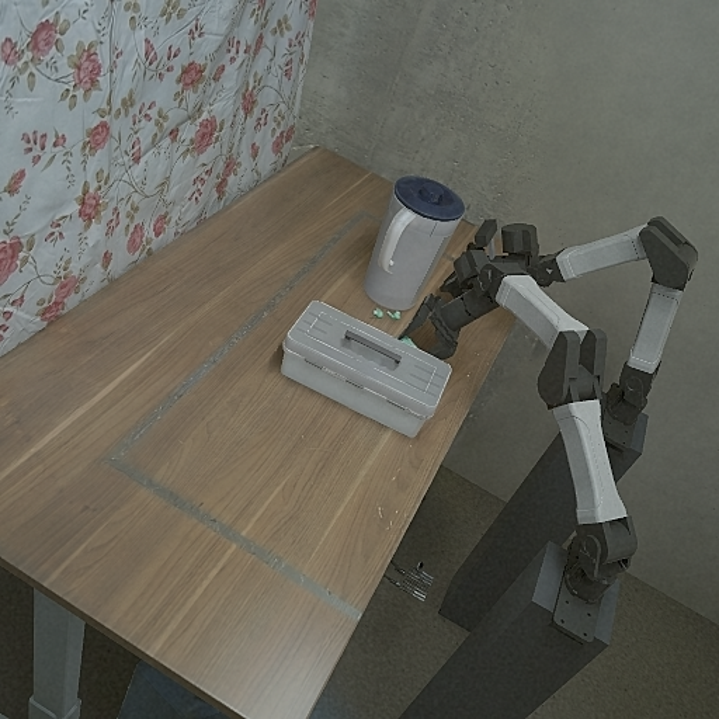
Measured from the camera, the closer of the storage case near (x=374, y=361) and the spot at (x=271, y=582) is the spot at (x=271, y=582).
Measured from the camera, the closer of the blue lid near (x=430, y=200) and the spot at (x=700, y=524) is the blue lid near (x=430, y=200).
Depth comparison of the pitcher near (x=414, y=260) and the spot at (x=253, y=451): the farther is the pitcher near (x=414, y=260).
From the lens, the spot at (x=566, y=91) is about 1.78 metres away.
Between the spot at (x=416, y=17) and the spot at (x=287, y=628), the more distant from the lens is the spot at (x=416, y=17).
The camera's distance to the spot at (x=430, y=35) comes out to 1.85 metres.
